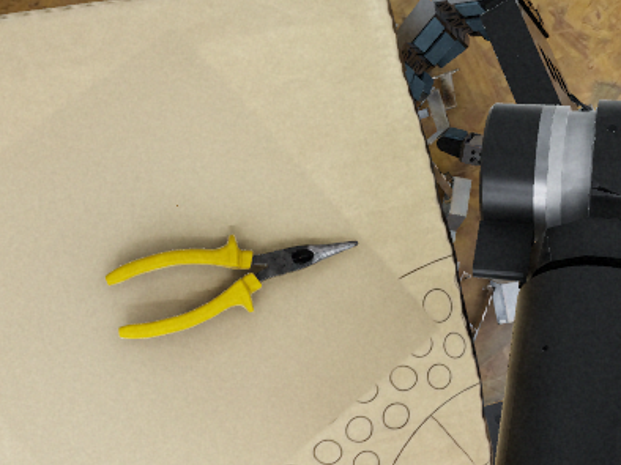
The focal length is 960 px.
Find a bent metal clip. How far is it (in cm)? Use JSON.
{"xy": [442, 120], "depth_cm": 94.7}
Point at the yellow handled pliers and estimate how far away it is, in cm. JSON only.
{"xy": [278, 262], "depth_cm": 69.4}
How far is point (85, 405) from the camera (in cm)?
67.9
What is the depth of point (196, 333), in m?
0.69
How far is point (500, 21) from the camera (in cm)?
81.6
